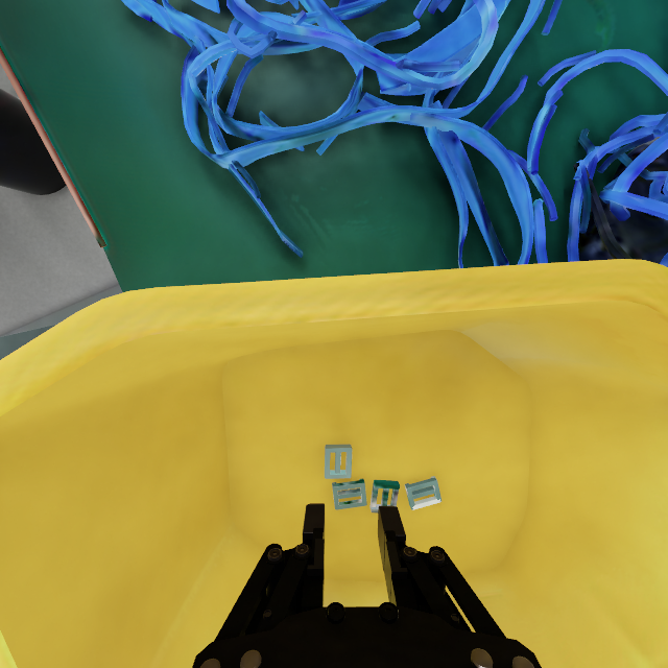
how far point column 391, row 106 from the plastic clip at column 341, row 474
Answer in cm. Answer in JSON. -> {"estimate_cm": 19.6}
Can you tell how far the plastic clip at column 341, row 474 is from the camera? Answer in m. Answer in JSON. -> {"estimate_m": 0.214}
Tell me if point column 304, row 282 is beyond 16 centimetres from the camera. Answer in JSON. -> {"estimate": false}
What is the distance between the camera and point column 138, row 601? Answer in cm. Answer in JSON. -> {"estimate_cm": 14.8}
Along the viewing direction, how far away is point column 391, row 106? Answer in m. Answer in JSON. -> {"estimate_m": 0.168}
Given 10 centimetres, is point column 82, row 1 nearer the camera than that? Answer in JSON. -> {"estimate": false}
